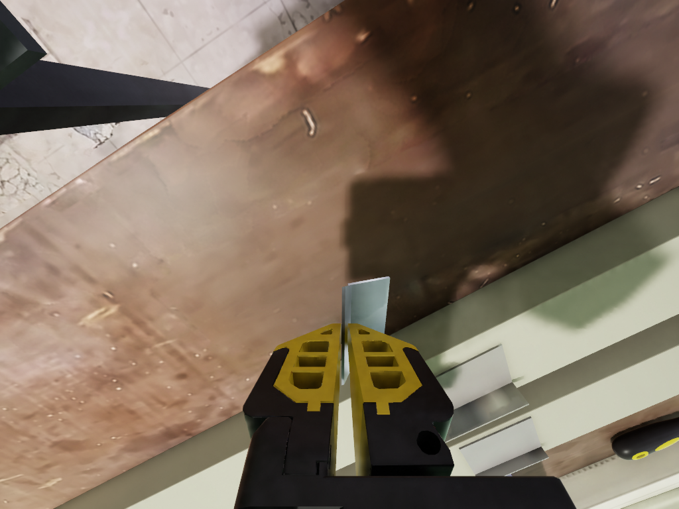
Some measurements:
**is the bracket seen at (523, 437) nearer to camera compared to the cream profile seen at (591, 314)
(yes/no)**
No

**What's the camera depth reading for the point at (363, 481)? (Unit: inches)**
2.5 inches

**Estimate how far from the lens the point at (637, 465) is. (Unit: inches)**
14.6 inches

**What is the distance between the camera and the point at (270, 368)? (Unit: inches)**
4.0 inches

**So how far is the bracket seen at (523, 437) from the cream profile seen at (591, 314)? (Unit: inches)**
5.4 inches

